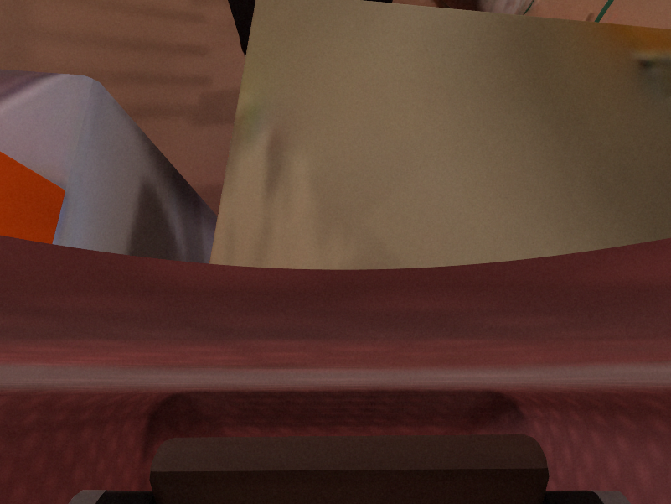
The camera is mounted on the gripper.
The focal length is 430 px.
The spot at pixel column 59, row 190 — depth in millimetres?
about 309 millimetres

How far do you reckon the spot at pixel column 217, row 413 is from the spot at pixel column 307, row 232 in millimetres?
about 104 millimetres

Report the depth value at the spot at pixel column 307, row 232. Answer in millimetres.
about 242 millimetres

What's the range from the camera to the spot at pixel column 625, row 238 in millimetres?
about 240 millimetres

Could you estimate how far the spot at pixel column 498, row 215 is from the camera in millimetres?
about 244 millimetres

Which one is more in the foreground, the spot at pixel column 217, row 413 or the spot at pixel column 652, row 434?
the spot at pixel column 652, row 434

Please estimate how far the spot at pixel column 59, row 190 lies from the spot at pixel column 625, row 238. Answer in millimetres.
about 372 millimetres

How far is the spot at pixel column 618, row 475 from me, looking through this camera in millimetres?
about 148 millimetres

